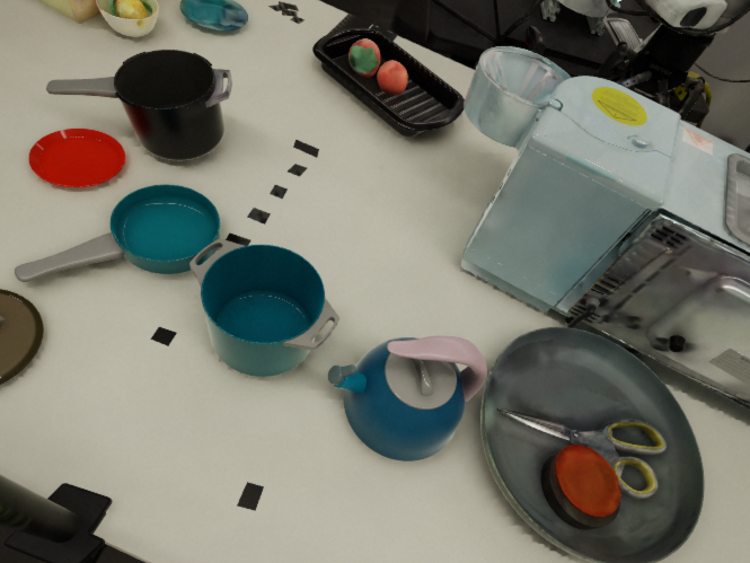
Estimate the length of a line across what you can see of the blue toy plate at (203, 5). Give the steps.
Real span ≈ 10.4 cm
Edge pixels: (181, 1), (246, 22)
Span in the image = √((246 - 181)² + (22 - 1)²) = 68 px
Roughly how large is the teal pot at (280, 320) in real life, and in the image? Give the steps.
Real span ≈ 13.6 cm
Edge pixels: (234, 242), (293, 368)
Span in the image = √((293 - 234)² + (368 - 242)²) = 139 px
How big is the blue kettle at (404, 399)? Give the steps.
Real span ≈ 14.7 cm
Edge pixels: (350, 426), (486, 361)
Span in the image = √((486 - 350)² + (426 - 361)²) = 151 px
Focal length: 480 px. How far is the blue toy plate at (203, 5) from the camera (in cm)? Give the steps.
Depth = focal length · real span / span in the image = 480 · 10.4 / 68 = 73.4 cm
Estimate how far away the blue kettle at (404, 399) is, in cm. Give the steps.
Depth = focal length · real span / span in the image = 480 · 14.7 / 151 = 46.7 cm
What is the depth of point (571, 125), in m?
0.470
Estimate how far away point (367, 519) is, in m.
0.442
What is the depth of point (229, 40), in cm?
76.6
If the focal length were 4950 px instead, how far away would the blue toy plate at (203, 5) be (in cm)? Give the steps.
Depth = focal length · real span / span in the image = 4950 · 10.4 / 68 = 757.1 cm
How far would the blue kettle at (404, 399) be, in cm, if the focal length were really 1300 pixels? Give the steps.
Depth = focal length · real span / span in the image = 1300 · 14.7 / 151 = 126.6 cm
